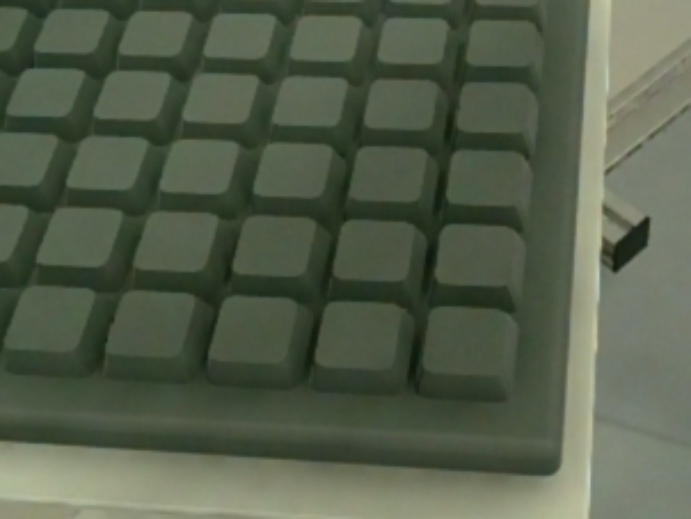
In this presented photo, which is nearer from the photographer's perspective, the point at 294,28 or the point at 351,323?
the point at 351,323

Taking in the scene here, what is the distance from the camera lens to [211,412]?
8.28 inches

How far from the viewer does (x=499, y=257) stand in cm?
21.5

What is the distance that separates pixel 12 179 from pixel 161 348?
0.055 metres

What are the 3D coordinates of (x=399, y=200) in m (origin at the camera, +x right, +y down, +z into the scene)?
(0.010, -0.011, 0.227)

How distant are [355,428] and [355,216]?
0.151 ft

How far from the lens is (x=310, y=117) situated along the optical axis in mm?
243

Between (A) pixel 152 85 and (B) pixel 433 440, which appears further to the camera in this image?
(A) pixel 152 85

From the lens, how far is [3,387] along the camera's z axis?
22.0 cm

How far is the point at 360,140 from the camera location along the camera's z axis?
0.243m

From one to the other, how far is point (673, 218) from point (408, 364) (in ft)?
1.777

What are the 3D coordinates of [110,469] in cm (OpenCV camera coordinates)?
(-4.2, 3.8, 21.9)

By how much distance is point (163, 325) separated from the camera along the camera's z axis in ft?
0.709

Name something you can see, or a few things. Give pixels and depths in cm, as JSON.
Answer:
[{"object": "computer keyboard", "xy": [266, 179], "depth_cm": 23.4}]

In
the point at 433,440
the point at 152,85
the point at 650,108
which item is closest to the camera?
the point at 433,440

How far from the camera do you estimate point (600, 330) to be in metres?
0.673

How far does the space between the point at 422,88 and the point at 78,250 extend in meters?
0.076

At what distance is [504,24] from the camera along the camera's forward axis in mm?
253
